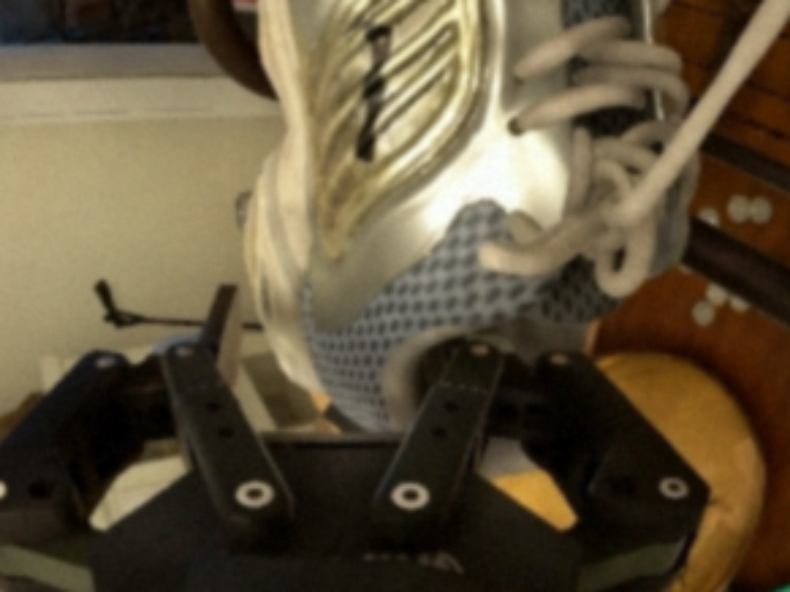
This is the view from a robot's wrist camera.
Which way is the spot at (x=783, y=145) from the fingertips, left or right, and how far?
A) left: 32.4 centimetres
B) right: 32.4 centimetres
B)
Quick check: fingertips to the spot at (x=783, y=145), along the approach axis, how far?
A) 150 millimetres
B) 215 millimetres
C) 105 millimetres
B)
